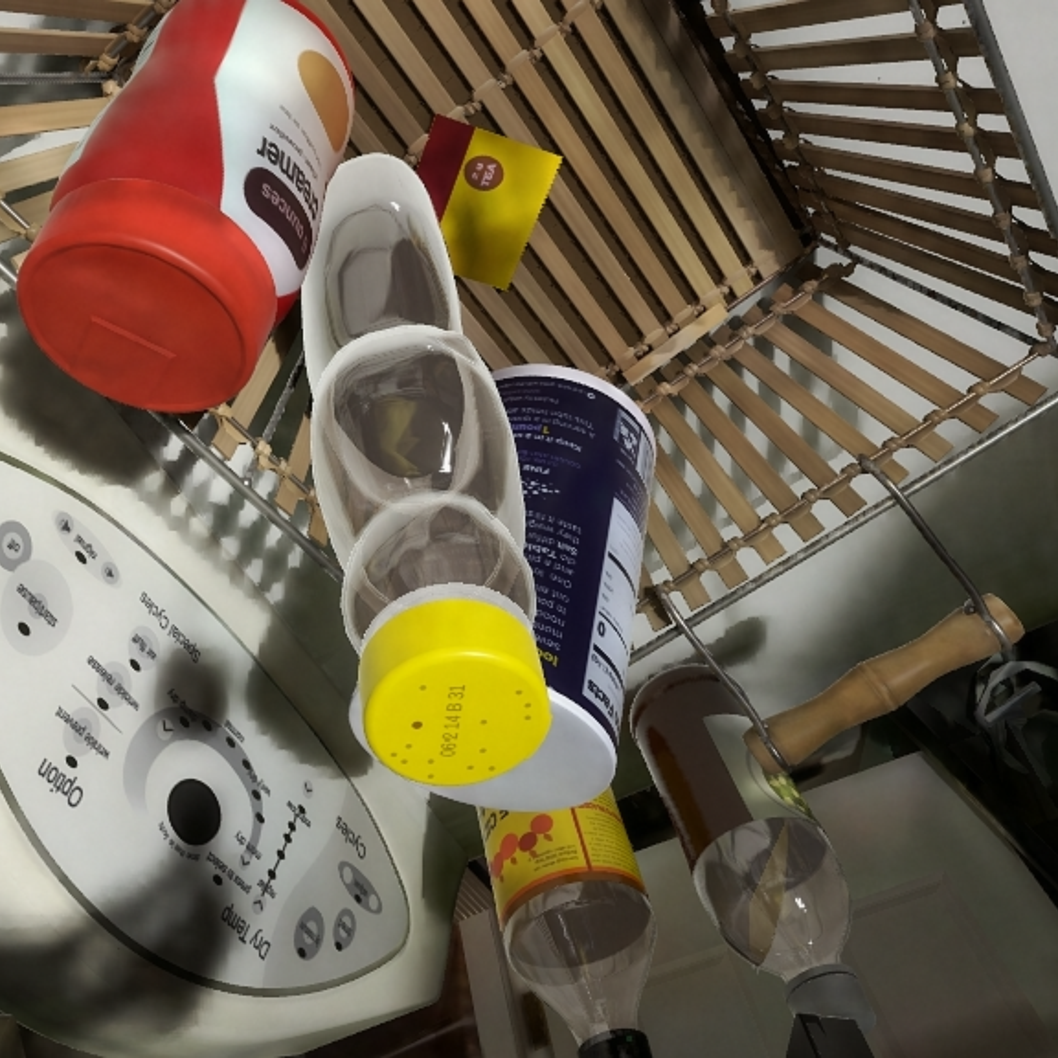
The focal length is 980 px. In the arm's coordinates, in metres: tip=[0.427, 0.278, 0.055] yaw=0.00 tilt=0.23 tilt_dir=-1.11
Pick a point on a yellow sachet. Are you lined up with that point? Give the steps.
Yellow sachet: at (506, 186)
Where the gripper would land: (344, 474)
Gap right in the picture ≈ 0.073 m
Gap up in the picture ≈ 0.010 m
Picture right, in the arm's axes = (cos(yaw), sin(yaw)) = (cos(0.00), sin(0.00)) = (1.000, 0.000)
Picture up, in the arm's axes = (-sin(yaw), cos(yaw)) = (0.000, 1.000)
Move = gap right * picture right + gap up * picture up = 0.073 * (1.000, 0.000) + 0.010 * (0.000, 1.000) = (0.073, 0.010) m
New position = tip + move = (0.427, 0.278) + (0.073, 0.010) = (0.500, 0.288) m
Length of the move = sqrt(0.073^2 + 0.010^2) = 0.074 m
Lined up (within 0.02 m)? 0.074 >= 0.02, so no
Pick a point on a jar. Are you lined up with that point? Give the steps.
Jar: at (204, 81)
Where the gripper would land: (344, 474)
Gap right in the picture ≈ -0.029 m
Gap up in the picture ≈ 0.063 m
Picture right, in the arm's axes = (cos(yaw), sin(yaw)) = (cos(0.00), sin(0.00)) = (1.000, 0.000)
Picture up, in the arm's axes = (-sin(yaw), cos(yaw)) = (0.000, 1.000)
Move = gap right * picture right + gap up * picture up = -0.029 * (1.000, 0.000) + 0.063 * (0.000, 1.000) = (-0.029, 0.063) m
New position = tip + move = (0.427, 0.278) + (-0.029, 0.063) = (0.398, 0.341) m
Length of the move = sqrt((-0.029)^2 + 0.063^2) = 0.069 m
Lined up (within 0.02 m)? 0.069 >= 0.02, so no
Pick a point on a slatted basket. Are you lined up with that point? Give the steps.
Slatted basket: at (623, 223)
Where the gripper would land: (344, 474)
Gap right in the picture ≈ 0.120 m
Gap up in the picture ≈ -0.006 m, ignoring height (the point only appears above the landing spot because of the viewpoint)
Picture right, in the arm's axes = (cos(yaw), sin(yaw)) = (cos(0.00), sin(0.00)) = (1.000, 0.000)
Picture up, in the arm's axes = (-sin(yaw), cos(yaw)) = (0.000, 1.000)
Move = gap right * picture right + gap up * picture up = 0.120 * (1.000, 0.000) + (-0.006) * (0.000, 1.000) = (0.120, -0.006) m
New position = tip + move = (0.427, 0.278) + (0.120, -0.006) = (0.547, 0.272) m
Length of the move = sqrt(0.120^2 + (-0.006)^2) = 0.120 m
Lined up (within 0.02 m)? 0.120 >= 0.02, so no
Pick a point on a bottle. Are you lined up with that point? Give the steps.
Bottle: at (561, 952)
Where the gripper would land: (344, 474)
Gap right in the picture ≈ 0.089 m
Gap up in the picture ≈ -0.274 m
Picture right, in the arm's axes = (cos(yaw), sin(yaw)) = (cos(0.00), sin(0.00)) = (1.000, 0.000)
Picture up, in the arm's axes = (-sin(yaw), cos(yaw)) = (0.000, 1.000)
Move = gap right * picture right + gap up * picture up = 0.089 * (1.000, 0.000) + (-0.274) * (0.000, 1.000) = (0.089, -0.274) m
New position = tip + move = (0.427, 0.278) + (0.089, -0.274) = (0.516, 0.004) m
Length of the move = sqrt(0.089^2 + (-0.274)^2) = 0.288 m
Lined up (within 0.02 m)? 0.288 >= 0.02, so no
